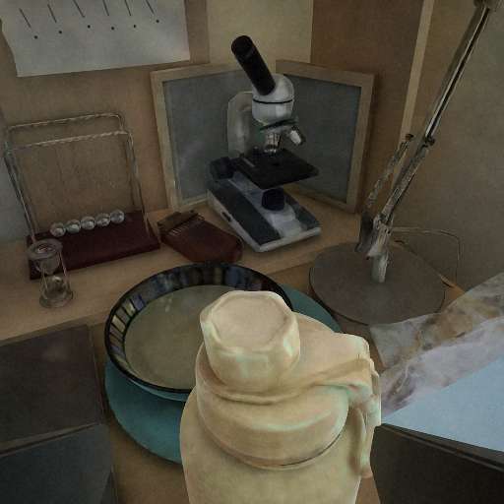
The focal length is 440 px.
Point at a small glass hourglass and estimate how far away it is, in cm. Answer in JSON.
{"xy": [49, 257], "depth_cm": 52.3}
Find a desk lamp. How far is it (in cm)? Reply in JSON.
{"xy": [411, 288], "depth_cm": 56.6}
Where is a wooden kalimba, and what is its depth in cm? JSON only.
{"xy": [183, 227], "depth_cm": 68.2}
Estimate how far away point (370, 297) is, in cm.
55.4
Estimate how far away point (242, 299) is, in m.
0.190
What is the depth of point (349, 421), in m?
0.201
